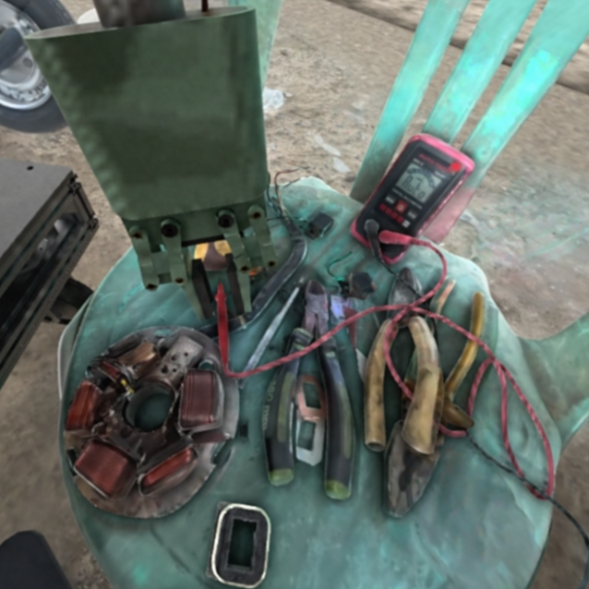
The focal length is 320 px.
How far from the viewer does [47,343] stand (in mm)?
687

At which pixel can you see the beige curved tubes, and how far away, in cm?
(414, 431), 25.8 cm

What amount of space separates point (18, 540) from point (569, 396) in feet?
2.196

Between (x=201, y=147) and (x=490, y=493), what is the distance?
30.1 centimetres

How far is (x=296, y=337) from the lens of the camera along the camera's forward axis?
0.956 feet

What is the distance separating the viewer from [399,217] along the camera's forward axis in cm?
33.0

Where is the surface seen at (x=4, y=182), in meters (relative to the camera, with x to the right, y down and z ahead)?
(-0.423, -0.167, 0.408)

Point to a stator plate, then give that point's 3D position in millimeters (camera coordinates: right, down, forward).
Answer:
(171, 473), at (-73, 97, 207)

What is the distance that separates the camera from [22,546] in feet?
1.592

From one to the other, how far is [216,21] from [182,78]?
2.7 cm

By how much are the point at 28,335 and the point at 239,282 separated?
1.293 ft

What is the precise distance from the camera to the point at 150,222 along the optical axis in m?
0.185

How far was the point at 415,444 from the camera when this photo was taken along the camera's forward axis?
25.6 cm

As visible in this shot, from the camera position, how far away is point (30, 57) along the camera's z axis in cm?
74.4

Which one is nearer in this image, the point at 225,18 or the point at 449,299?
the point at 225,18

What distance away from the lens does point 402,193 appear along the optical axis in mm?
322

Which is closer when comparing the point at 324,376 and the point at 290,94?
the point at 324,376

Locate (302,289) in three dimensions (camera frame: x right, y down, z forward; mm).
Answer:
(6, -13, 327)

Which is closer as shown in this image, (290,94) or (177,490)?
(177,490)
